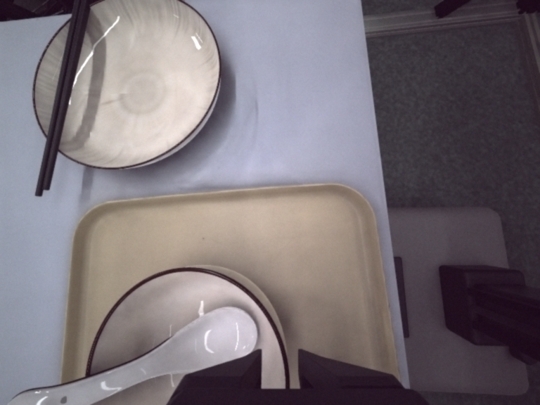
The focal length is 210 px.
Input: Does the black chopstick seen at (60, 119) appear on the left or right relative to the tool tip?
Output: left
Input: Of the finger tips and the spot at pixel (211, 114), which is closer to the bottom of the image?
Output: the finger tips
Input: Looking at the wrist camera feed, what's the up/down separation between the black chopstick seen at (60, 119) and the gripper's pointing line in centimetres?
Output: up 17.6 centimetres
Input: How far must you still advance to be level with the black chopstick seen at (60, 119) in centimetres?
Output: 3.4 centimetres
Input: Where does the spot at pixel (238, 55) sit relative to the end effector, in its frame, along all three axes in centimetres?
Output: left 3.9 centimetres / up 26.3 centimetres / forward 5.8 centimetres
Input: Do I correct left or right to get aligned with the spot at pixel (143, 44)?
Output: left
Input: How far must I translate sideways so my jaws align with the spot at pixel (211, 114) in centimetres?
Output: left 6.5 centimetres
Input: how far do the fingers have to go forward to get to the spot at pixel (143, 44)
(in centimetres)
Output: 5.7 centimetres
